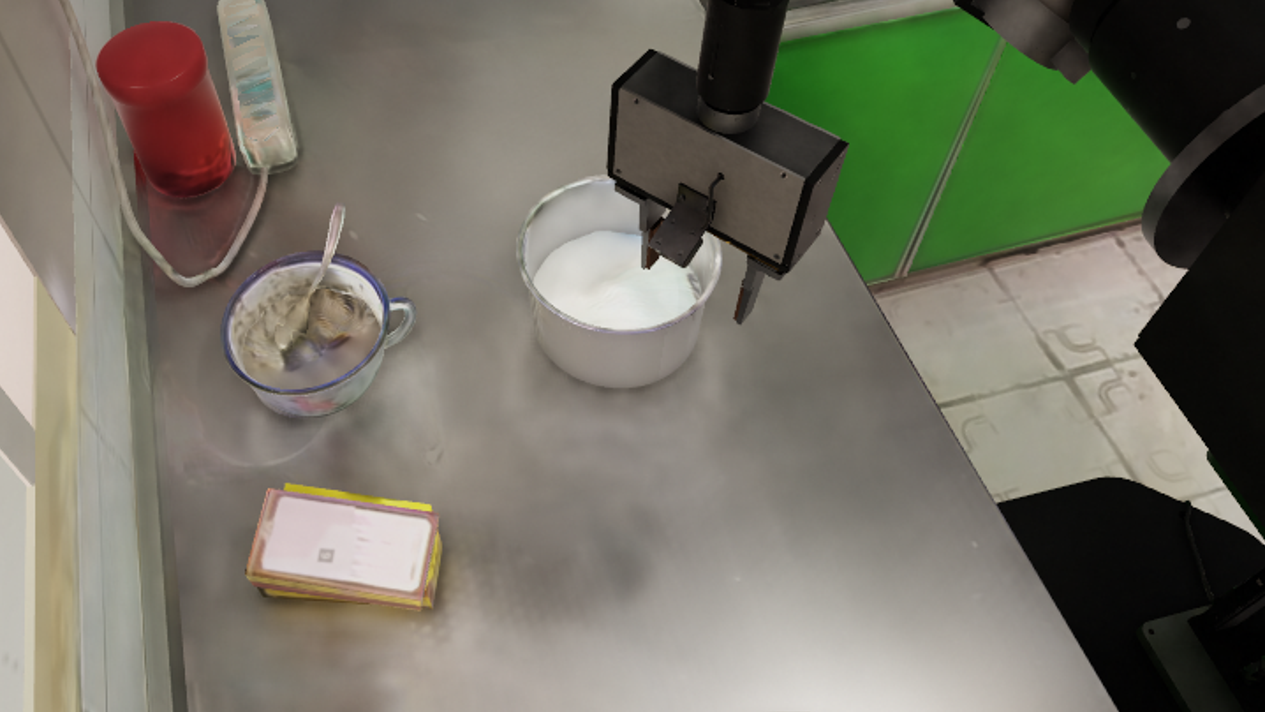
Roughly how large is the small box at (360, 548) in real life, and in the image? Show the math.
Real span ≈ 12.0 cm
Edges: (255, 532), (431, 559)
Span in pixels = √((431 - 255)² + (559 - 532)²) = 178 px
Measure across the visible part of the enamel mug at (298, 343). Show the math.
Real span ≈ 13.3 cm
Edges: (259, 397), (359, 262)
Span in pixels = √((359 - 259)² + (397 - 262)²) = 168 px
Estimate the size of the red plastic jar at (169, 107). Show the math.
Real span ≈ 15.8 cm
Edges: (136, 25), (204, 193)
Span in pixels = √((204 - 136)² + (193 - 25)²) = 181 px
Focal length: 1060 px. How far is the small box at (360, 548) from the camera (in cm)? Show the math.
Depth = focal length × real span / span in pixels = 1060 × 12.0 / 178 = 71.5 cm
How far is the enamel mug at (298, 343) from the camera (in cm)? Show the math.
Depth = focal length × real span / span in pixels = 1060 × 13.3 / 168 = 83.9 cm
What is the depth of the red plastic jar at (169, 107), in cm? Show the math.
Depth = focal length × real span / span in pixels = 1060 × 15.8 / 181 = 92.5 cm
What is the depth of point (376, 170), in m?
1.005
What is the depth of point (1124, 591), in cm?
120.9
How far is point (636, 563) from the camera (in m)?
0.766
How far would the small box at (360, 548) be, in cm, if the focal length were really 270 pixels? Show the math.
Depth = focal length × real span / span in pixels = 270 × 12.0 / 178 = 18.2 cm
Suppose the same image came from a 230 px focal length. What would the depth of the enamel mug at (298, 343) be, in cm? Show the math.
Depth = focal length × real span / span in pixels = 230 × 13.3 / 168 = 18.2 cm
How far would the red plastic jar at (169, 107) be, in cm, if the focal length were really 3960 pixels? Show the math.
Depth = focal length × real span / span in pixels = 3960 × 15.8 / 181 = 345.7 cm
